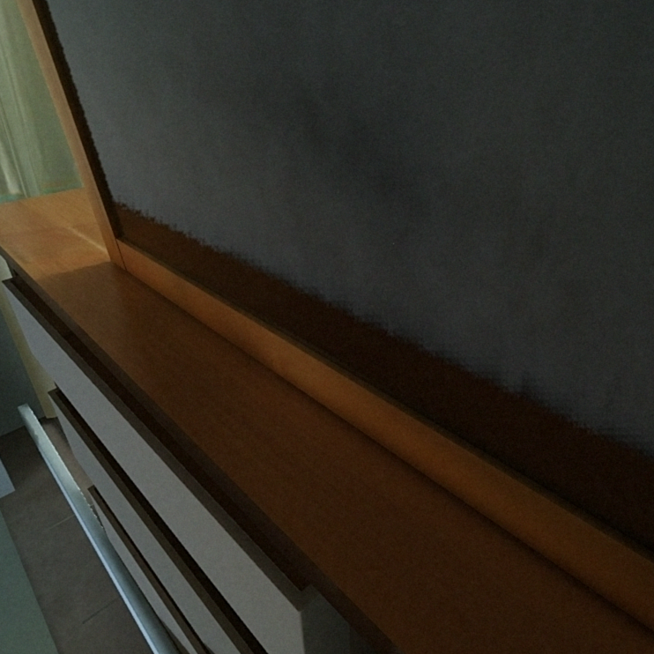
Input: does the camera sit more than 20cm from the surface at [216, 249]
(A) Yes
(B) No
Output: (A)
Input: How far does the surface at [322, 233] sit from the surface at [518, 335]?
(A) 12.1cm
(B) 3.0cm
(C) 4.8cm
(D) 7.6cm
Output: (A)
Input: Say how far the surface at [216, 249] is from the surface at [559, 308].
(A) 19.0cm
(B) 26.7cm
Output: (B)
Input: Find the distance between the surface at [108, 395] and the surface at [160, 204].
(A) 4.9cm
(B) 2.3cm
(C) 10.4cm
(D) 21.8cm
Output: (D)
Input: How far is the surface at [174, 10] from where the picture was taken?
(A) 27.9cm
(B) 15.1cm
Output: (A)
Input: Is the surface at [160, 204] nearer the camera than the surface at [518, 335], or is it the reverse?
(A) the surface at [160, 204]
(B) the surface at [518, 335]
Output: (B)
